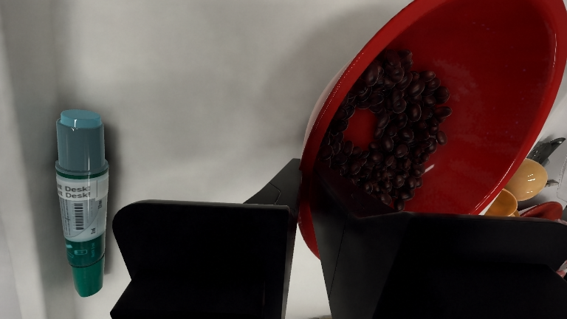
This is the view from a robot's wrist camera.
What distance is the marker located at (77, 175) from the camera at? around 12.1 centimeters
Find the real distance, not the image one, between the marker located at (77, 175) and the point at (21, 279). around 7.6 centimeters
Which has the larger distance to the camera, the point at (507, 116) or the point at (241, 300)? the point at (507, 116)
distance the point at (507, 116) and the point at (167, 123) around 21.8 centimeters
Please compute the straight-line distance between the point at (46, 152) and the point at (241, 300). around 14.6 centimeters
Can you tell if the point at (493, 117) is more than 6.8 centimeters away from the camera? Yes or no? yes
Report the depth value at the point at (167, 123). around 14.6 centimeters
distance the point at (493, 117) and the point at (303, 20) around 14.1 centimeters
